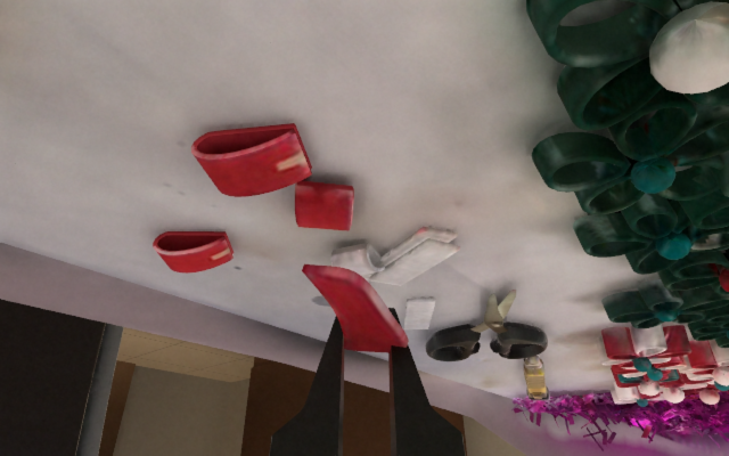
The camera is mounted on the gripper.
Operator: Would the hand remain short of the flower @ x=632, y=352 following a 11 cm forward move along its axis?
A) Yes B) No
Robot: B
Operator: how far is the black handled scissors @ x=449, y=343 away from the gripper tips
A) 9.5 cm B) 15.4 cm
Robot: B
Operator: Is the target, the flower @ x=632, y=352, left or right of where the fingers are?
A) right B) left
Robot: A
